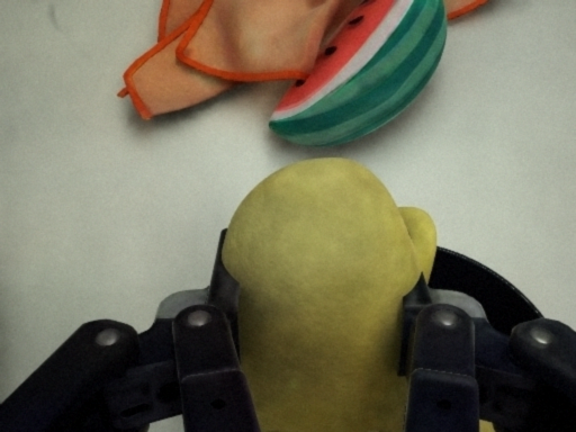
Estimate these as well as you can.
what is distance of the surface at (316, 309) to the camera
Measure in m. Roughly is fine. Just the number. 0.14
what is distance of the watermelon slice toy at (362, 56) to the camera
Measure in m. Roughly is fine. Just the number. 0.32
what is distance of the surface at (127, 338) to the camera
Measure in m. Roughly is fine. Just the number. 0.13
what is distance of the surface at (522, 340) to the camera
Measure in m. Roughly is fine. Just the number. 0.13
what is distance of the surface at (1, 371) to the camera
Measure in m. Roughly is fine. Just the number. 0.30
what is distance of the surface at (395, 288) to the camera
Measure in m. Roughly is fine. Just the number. 0.14
